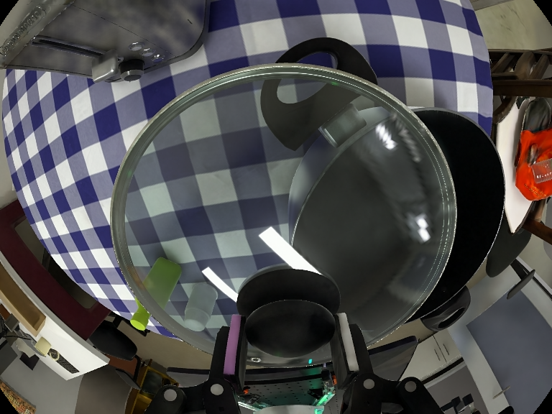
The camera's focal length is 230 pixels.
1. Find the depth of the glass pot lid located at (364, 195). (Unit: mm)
98mm
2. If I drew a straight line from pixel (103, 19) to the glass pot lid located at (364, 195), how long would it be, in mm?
185mm
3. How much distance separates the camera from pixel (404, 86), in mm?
209mm
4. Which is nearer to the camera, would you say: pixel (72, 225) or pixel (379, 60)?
pixel (379, 60)
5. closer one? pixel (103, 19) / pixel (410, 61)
pixel (103, 19)
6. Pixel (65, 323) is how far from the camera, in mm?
520mm
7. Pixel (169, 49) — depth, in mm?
158mm
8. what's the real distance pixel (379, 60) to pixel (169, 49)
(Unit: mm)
217mm
